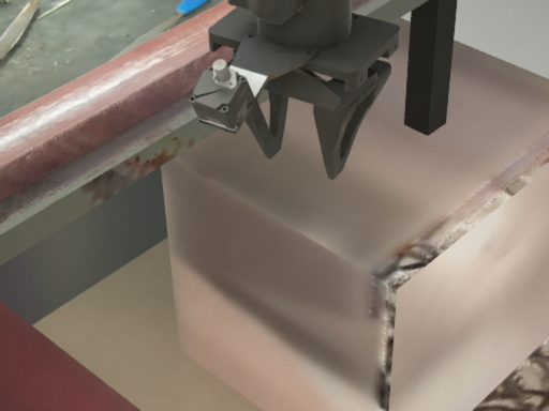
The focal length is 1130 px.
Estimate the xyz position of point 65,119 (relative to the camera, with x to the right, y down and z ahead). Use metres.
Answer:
(-0.156, -0.065, 0.844)

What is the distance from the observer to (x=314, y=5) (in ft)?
2.113

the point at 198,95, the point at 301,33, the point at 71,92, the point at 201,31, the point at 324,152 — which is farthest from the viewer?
the point at 201,31

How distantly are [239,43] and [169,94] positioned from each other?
0.776ft

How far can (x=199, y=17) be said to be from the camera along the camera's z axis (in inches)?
37.82

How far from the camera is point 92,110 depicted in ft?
2.795

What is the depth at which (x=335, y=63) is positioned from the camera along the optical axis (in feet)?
2.137

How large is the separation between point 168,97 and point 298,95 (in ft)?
0.829

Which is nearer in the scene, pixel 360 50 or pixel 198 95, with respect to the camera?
pixel 198 95

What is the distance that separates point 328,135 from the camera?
26.96 inches

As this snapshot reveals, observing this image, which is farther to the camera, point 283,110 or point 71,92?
point 71,92

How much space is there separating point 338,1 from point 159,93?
27.5cm

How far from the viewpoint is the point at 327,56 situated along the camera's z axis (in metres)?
0.658

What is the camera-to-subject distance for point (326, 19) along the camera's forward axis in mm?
652

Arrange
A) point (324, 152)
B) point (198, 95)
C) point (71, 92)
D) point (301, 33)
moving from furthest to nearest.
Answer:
point (71, 92), point (324, 152), point (301, 33), point (198, 95)

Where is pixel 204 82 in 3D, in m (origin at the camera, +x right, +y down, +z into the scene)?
(-0.039, -0.067, 0.618)

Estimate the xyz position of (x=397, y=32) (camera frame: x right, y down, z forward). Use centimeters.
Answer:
(7.4, -10.4, 67.9)

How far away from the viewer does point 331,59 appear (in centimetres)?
65.5

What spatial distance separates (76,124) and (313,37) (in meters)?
0.252

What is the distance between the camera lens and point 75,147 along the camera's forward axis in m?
0.846

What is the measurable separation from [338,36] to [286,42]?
0.031 m

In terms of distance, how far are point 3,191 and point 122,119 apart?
11.4cm

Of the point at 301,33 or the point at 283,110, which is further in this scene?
the point at 283,110
